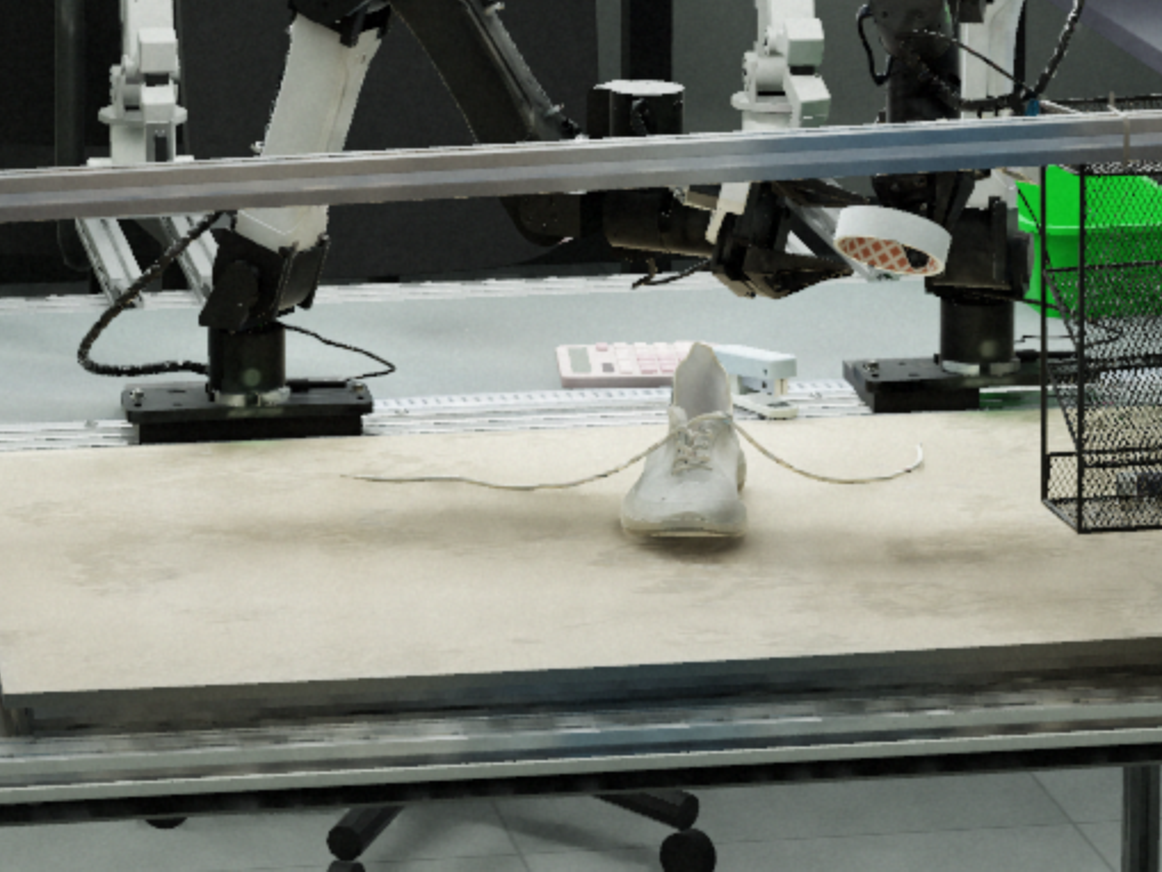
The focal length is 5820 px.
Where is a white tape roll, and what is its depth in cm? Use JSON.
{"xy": [873, 224], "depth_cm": 437.6}
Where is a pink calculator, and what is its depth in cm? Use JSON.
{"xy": [603, 361], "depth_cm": 491.9}
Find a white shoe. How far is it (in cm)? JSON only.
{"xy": [676, 498], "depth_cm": 435.6}
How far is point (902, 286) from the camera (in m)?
5.28
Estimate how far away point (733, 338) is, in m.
5.06
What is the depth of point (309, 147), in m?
4.62
